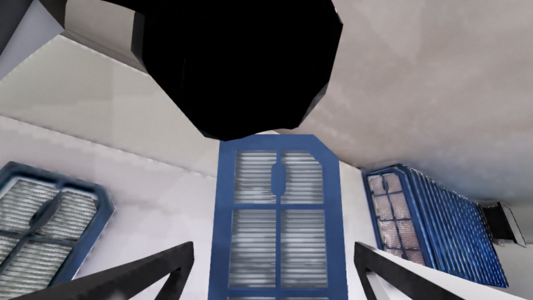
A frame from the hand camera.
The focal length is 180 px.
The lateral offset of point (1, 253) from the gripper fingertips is 21 centimetres to the left.
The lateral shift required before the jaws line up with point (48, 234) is 19 centimetres to the left.
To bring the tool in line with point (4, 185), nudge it left.
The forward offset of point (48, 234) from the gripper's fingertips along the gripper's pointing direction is 4 centimetres.
